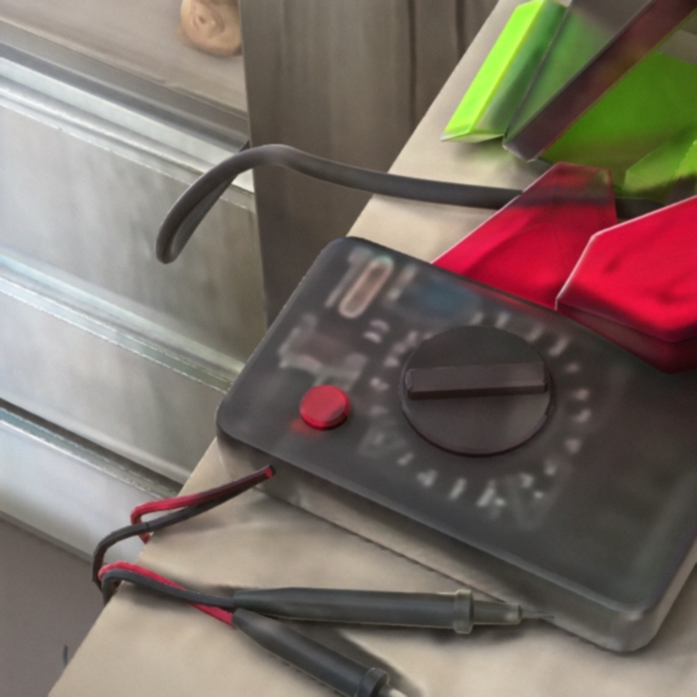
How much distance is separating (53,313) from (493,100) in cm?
54.2

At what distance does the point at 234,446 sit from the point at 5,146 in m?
0.499

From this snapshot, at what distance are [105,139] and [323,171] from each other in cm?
35.5

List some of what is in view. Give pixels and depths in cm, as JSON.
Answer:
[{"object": "black multimeter", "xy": [541, 506], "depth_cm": 50.8}, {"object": "probe", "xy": [330, 608], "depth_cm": 51.0}]

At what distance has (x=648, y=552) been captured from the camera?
499mm

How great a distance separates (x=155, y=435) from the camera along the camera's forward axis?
1.145 meters

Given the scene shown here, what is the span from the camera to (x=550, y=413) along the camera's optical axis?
1.717 ft

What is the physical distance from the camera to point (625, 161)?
1.958 feet

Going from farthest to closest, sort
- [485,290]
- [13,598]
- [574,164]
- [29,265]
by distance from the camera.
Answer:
[13,598] → [29,265] → [574,164] → [485,290]

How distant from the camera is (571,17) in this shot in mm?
609

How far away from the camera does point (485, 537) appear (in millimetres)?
503

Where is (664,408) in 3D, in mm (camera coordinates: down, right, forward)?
(15, 81, 523)

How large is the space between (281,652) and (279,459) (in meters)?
0.049

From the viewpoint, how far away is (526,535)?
1.650 ft

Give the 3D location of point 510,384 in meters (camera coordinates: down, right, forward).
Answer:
(0.009, 0.041, 0.520)

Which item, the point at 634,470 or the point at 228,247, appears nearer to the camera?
the point at 634,470

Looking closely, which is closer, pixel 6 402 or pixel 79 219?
pixel 79 219

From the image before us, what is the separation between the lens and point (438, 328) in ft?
1.770
